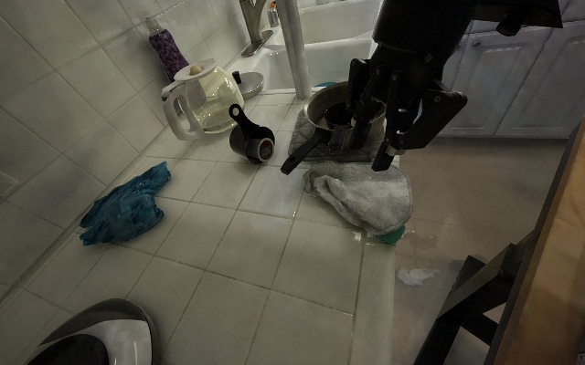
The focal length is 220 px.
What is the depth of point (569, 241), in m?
0.318
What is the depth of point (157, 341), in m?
0.292
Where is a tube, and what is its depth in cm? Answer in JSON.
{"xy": [297, 65], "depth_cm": 53.3}
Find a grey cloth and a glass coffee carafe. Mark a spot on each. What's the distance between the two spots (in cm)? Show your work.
Grey cloth: pixel (361, 191), depth ≈ 34.9 cm
Glass coffee carafe: pixel (195, 86), depth ≈ 49.6 cm
Difference in the image plane ≈ 39.4 cm
Depth difference = 49.6 − 34.9 = 14.7 cm
Straight-line distance = √(difference in the image plane² + depth difference²) = √(39.4² + 14.7²) = 42.1 cm
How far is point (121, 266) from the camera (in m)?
0.386
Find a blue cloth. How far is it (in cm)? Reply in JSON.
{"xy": [132, 199], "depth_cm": 42.9}
